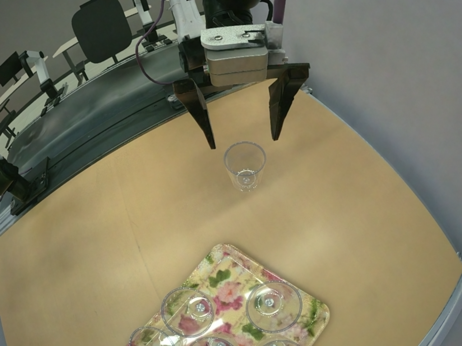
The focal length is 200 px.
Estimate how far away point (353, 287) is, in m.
0.241
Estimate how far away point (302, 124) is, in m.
0.426
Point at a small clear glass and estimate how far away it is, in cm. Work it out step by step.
Location: (250, 167)
Opposite edges: (238, 142), (256, 188)
Apparent size = sqrt((256 - 238)^2 + (188 - 142)^2) = 49 px
True size ≈ 8.3 cm
Distance from the camera = focal length * true size / apparent size = 200 * 8.3 / 49 = 33.9 cm
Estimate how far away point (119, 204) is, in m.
0.361
